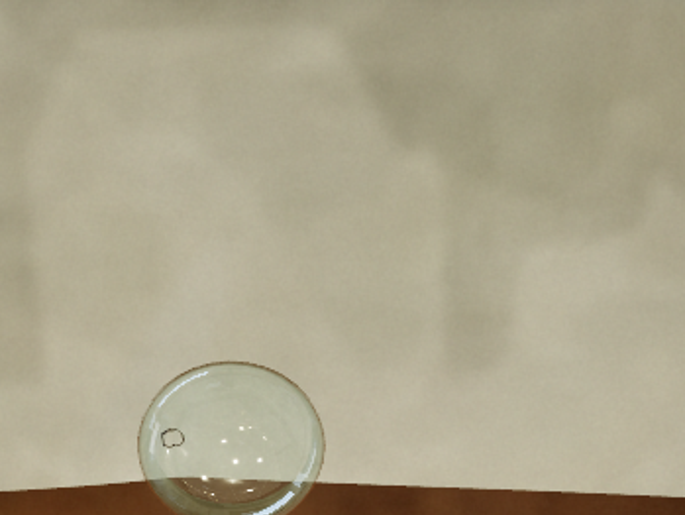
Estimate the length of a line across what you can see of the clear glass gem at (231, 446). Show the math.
Physical span ≈ 2.0 cm
Edge pixels: (137, 446), (325, 446)
Span in pixels = 325 − 137 = 188 px
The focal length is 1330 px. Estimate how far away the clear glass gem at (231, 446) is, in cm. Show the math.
Depth = focal length × physical span ÷ span in pixels = 1330 × 2.0 ÷ 188 = 14.1 cm
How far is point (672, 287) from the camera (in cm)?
13.6
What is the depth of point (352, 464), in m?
0.146
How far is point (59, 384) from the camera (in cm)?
14.0
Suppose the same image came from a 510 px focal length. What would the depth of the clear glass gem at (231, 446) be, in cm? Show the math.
Depth = focal length × physical span ÷ span in pixels = 510 × 2.0 ÷ 188 = 5.4 cm
